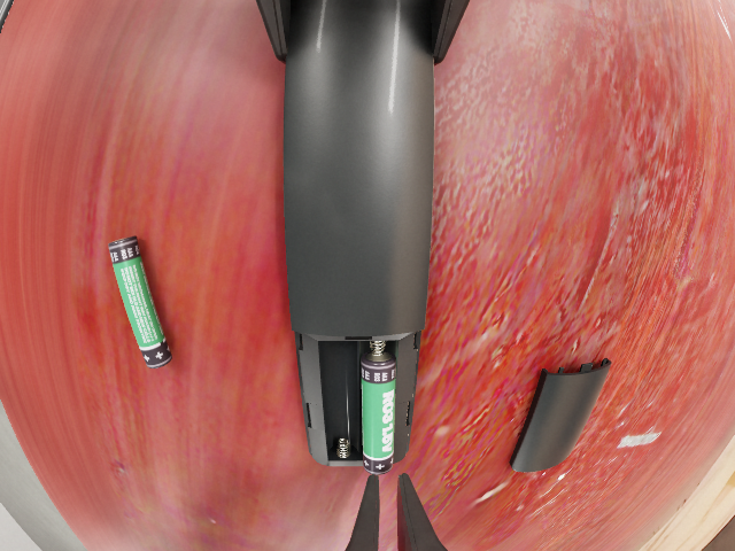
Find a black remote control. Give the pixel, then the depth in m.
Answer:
(346, 215), 0.072 m

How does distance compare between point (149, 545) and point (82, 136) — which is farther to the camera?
point (149, 545)

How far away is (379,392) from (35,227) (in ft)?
0.487

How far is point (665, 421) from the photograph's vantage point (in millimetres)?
131

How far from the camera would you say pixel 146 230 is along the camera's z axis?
8.3 centimetres

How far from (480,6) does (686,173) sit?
11.5 cm

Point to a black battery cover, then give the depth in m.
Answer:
(550, 431), 0.106 m

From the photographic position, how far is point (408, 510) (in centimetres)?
6.7

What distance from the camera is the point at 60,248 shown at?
0.267 ft

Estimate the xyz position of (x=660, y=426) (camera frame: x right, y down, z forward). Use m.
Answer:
(0.197, 0.102, 0.132)

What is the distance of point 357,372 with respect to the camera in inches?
3.63

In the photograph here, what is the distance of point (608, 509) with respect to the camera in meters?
0.159

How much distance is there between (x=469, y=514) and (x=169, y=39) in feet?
0.795

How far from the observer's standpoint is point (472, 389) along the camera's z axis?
105 mm

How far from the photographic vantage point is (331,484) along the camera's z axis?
0.117m

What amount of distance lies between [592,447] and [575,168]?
0.475ft

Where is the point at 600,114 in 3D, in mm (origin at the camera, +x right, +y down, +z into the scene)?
(80, -55, 79)

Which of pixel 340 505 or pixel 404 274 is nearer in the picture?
pixel 404 274

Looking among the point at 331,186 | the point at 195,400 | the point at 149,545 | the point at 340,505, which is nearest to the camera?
the point at 331,186
